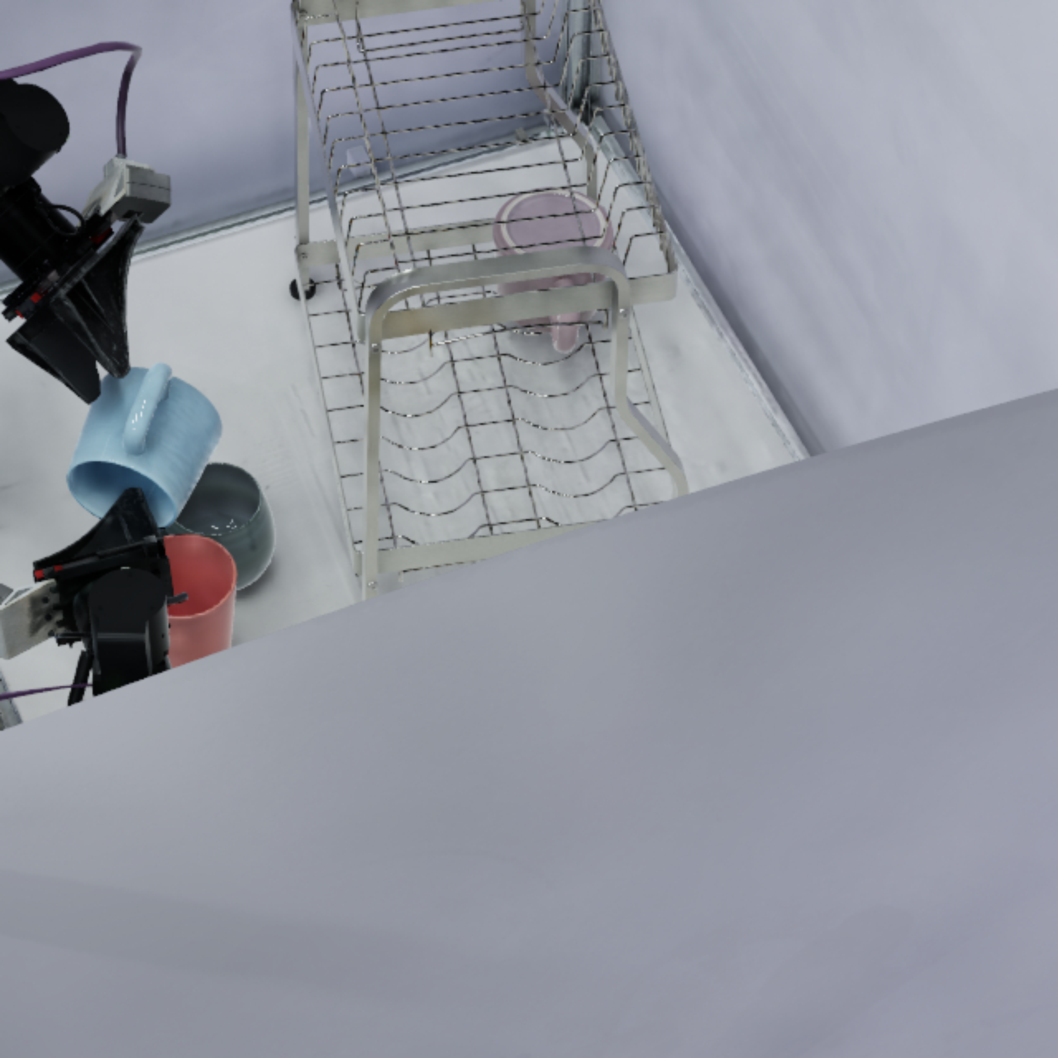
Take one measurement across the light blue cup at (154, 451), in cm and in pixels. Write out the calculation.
Physical size ≈ 9.8 cm
Endpoints: (86, 417), (201, 475)
Apparent size = √((201 - 86)² + (475 - 417)²) = 129 px
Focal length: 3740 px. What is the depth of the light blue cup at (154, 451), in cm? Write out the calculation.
Depth = focal length × physical size / apparent size = 3740 × 9.8 / 129 = 284.1 cm
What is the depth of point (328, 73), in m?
3.44
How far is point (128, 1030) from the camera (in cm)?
213.3
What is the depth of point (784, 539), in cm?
203.9
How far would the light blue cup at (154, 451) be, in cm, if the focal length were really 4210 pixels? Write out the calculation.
Depth = focal length × physical size / apparent size = 4210 × 9.8 / 129 = 319.8 cm
